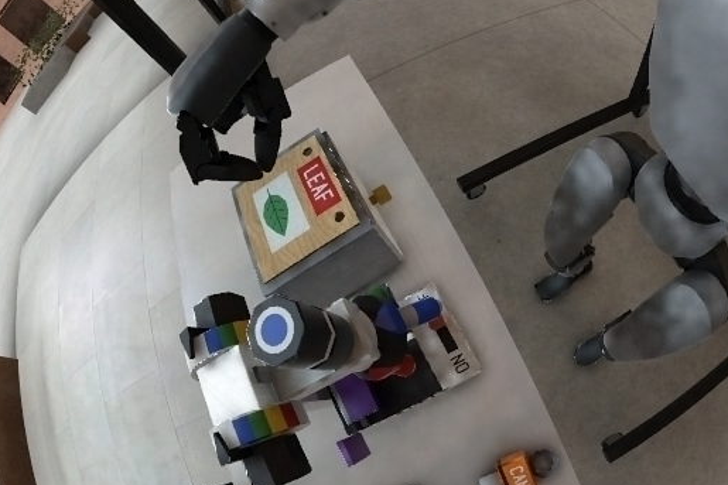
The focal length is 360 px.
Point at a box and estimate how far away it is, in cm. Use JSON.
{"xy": [382, 252], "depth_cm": 36.0}
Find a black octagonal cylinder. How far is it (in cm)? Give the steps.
Location: (300, 340)
Edges: (279, 367), (301, 302)
Apparent size = sqrt((301 - 279)^2 + (367 - 302)^2) = 69 px
Real size: about 2.9 cm
Distance = focal length * real size / apparent size = 360 * 2.9 / 69 = 15.1 cm
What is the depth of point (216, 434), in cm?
16.8
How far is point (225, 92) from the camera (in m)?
0.202
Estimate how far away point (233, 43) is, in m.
0.186
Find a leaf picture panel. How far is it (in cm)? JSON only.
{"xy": [280, 209], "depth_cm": 32.7}
